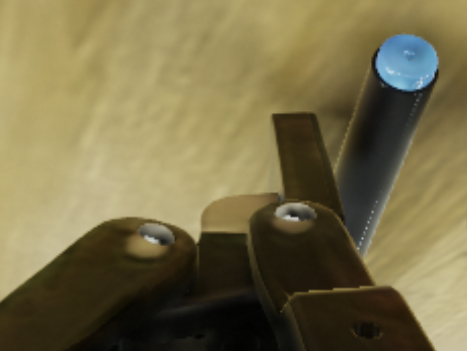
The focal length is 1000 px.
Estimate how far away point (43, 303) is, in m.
0.105
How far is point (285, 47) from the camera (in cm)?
15.6
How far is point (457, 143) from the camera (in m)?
0.179
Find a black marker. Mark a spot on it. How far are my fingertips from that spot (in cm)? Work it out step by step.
Where the fingertips would meet: at (387, 167), depth: about 17.0 cm
Black marker: at (411, 80), depth: about 14.5 cm
Forward = object depth - fingertip depth = 14.5 - 17.0 = -2.5 cm
Right of the fingertips: about -0.1 cm
Down from the fingertips: about -1.5 cm
Total distance = sqrt(forward^2 + right^2 + down^2) = sqrt((-2.5)^2 + (-0.1)^2 + (-1.5)^2) = 2.9 cm
